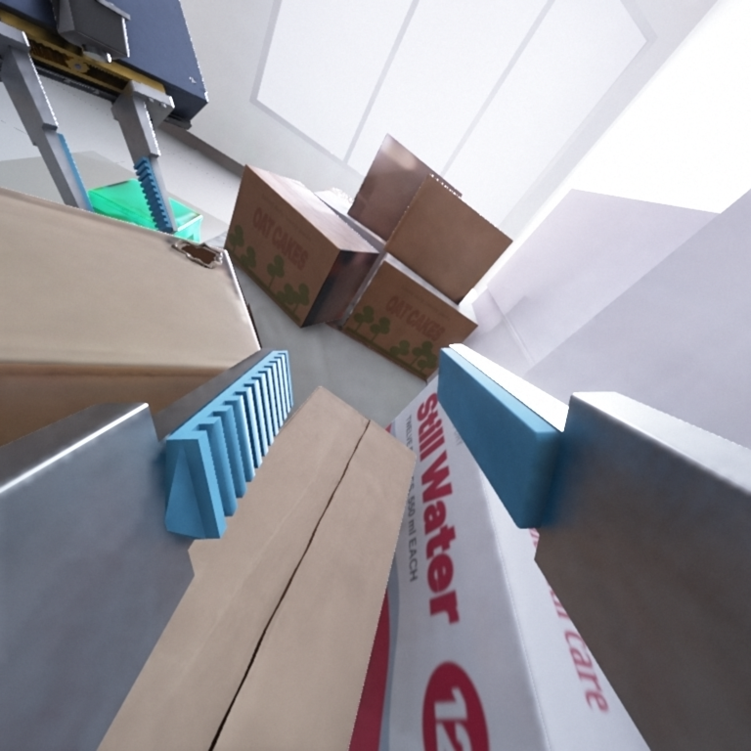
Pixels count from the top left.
Prompt: How would you describe where the spot at pixel (696, 307) is, relative to the fingers, on all three gripper axes?
Response: Right by 10.2 inches, then up by 0.2 inches, then forward by 5.5 inches.

Prompt: What advance is still needed to bring the fingertips level with the spot at pixel (407, 532)?
Response: 5.0 inches.

Prompt: Need to align with the spot at pixel (27, 356): what's my horizontal and vertical correction?
Response: Left by 4.3 inches, then up by 0.1 inches.

Prompt: Side of the spot at pixel (407, 532) with respect to the end effector: left or right?
Response: Right.

